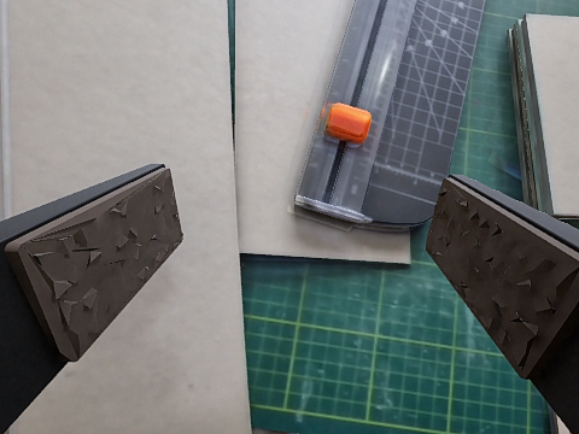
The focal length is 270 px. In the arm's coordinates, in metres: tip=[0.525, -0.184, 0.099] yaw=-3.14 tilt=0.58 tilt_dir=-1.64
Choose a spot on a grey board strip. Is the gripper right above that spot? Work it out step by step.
Grey board strip: at (567, 45)
Where the gripper would land: (298, 233)
Offset right in the image ~ 0.177 m
Offset up in the image ~ 0.135 m
Image right, in the arm's axes = (cos(yaw), sin(yaw)) = (cos(-3.14), sin(-3.14)) = (-1.000, -0.002)
Image up, in the arm's axes = (-sin(yaw), cos(yaw)) = (0.002, -1.000)
Move = offset right * image right + offset up * image up = 0.177 * (-1.000, -0.002) + 0.135 * (0.002, -1.000) = (-0.177, -0.135) m
Target = tip + move = (0.525, -0.184) + (-0.177, -0.135) = (0.348, -0.319) m
Distance to move = sqrt((-0.177)**2 + (-0.135)**2) = 0.223 m
Lined up (within 0.02 m)? 0.223 >= 0.02, so no
